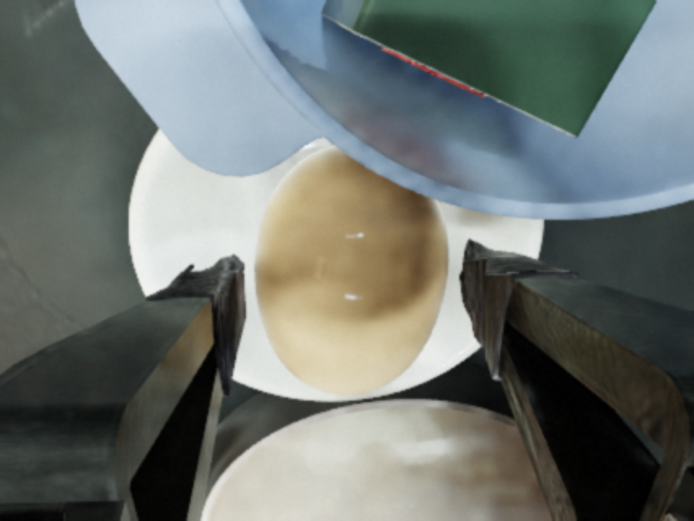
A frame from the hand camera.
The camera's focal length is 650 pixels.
Operator: For alignment with point (676, 13), what lateral step should the arm take (millimeters)?
Robot: right by 64 mm
Operator: For alignment with point (41, 329), what lateral step should the arm take (millimeters)?
Robot: left by 84 mm
Operator: For alignment with point (122, 290), what lateral step should the arm take (millimeters)?
Robot: left by 59 mm
Operator: What's the forward offset of point (676, 13) from the fingertips along the tool axis (millimeters)?
Robot: about 9 mm
Operator: Along the approach direction, how far is point (122, 290) past the fingertips (millimeters)?
Robot: about 20 mm
Operator: what depth is point (41, 329) at
Measure in millimeters.
Robot: about 181 mm
